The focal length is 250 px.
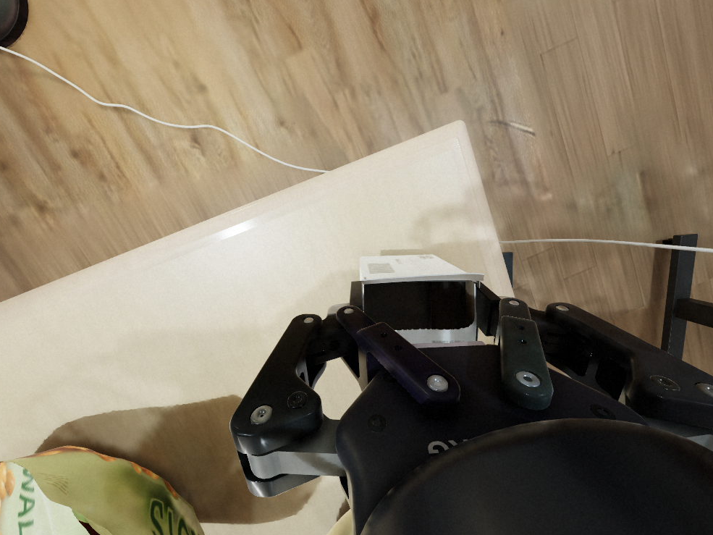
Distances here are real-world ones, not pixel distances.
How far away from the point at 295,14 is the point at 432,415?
1.26 metres

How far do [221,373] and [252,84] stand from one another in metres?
1.04

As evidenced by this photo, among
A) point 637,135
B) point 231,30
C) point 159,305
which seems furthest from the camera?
point 637,135

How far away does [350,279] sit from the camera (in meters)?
0.28

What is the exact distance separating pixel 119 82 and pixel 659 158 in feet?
6.94

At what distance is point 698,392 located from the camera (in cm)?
6.6

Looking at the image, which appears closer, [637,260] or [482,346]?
[482,346]

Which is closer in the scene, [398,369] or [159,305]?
[398,369]

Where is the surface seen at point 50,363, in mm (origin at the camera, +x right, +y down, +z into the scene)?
(-345, 108, 286)

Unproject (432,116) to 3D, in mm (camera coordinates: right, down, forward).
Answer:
(295, -585, 935)

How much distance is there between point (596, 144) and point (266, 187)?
4.363ft

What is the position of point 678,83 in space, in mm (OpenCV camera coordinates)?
(1260, -719, 924)

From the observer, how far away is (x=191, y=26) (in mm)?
873

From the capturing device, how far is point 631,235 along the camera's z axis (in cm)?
102.9

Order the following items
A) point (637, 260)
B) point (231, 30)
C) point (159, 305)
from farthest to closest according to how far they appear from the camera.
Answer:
1. point (637, 260)
2. point (231, 30)
3. point (159, 305)

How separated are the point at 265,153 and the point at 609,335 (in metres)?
1.08

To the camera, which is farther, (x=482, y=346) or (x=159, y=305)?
(x=159, y=305)

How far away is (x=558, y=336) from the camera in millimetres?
111

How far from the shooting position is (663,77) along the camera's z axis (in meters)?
0.92

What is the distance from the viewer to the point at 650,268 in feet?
3.47

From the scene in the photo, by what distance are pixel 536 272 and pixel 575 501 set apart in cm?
127.2

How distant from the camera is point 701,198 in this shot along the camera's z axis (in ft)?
3.29

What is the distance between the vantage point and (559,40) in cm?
89.3
